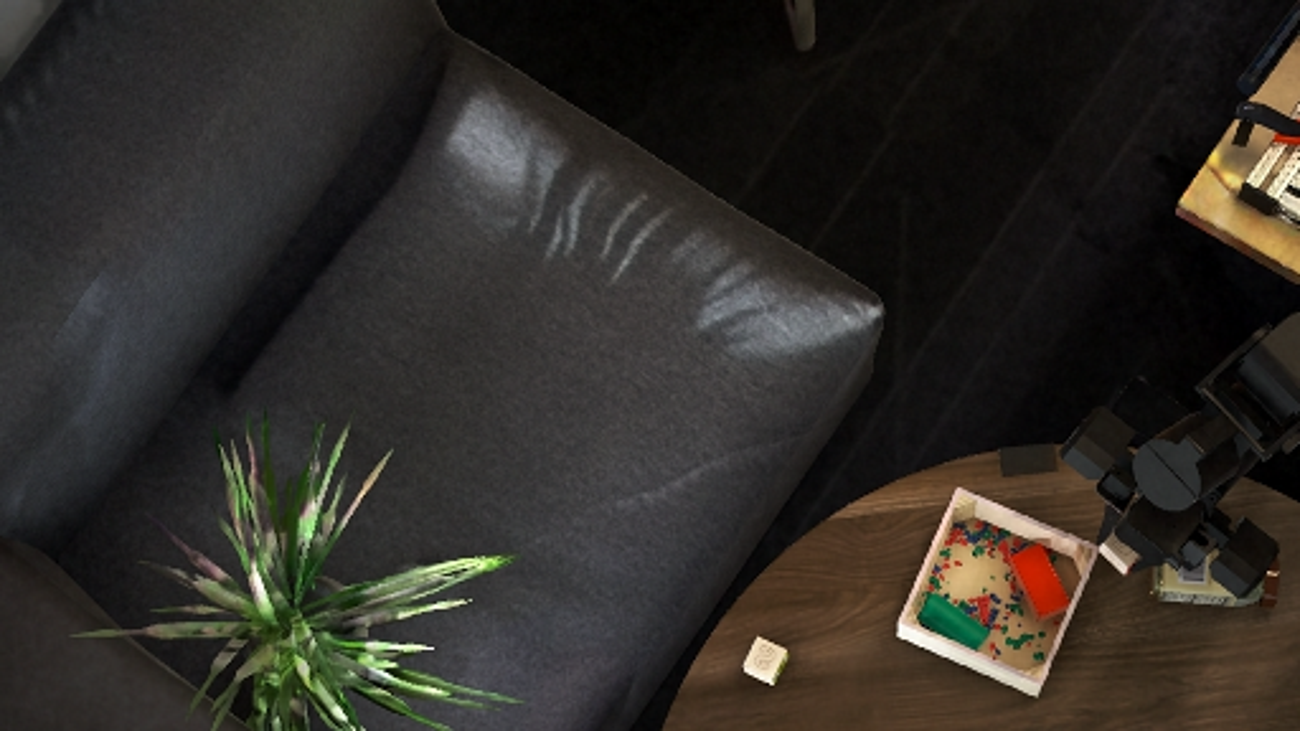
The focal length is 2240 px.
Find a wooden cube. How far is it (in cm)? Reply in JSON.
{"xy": [762, 663], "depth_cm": 195.5}
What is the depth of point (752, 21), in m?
3.33
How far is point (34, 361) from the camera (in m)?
2.46
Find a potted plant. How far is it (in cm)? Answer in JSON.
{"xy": [300, 635], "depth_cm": 246.1}
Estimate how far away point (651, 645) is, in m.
2.67
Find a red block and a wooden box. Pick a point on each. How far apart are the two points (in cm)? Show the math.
Red block: pixel (1054, 602), depth: about 194.2 cm
Wooden box: pixel (976, 572), depth: about 198.6 cm
Offset across the image: about 6.6 cm
Depth offset = 198.6 - 194.2 = 4.4 cm
Total distance = sqrt(offset across the image^2 + depth offset^2) = sqrt(6.6^2 + 4.4^2) = 7.9 cm
